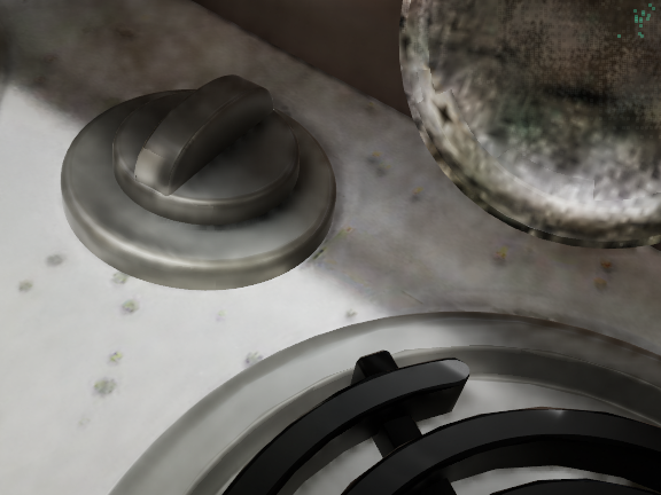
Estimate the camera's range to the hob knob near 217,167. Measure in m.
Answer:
0.141 m
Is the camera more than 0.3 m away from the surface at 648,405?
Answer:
No
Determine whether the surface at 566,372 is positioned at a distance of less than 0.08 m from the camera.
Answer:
No
